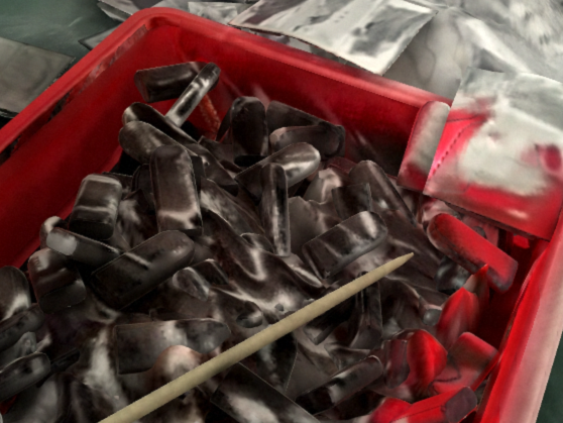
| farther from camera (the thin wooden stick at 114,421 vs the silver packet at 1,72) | silver packet |
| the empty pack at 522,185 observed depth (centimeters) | 46.6 |
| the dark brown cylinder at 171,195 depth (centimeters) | 42.8 |
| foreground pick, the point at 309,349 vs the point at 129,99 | point at 309,349 |
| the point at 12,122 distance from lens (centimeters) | 45.4 |
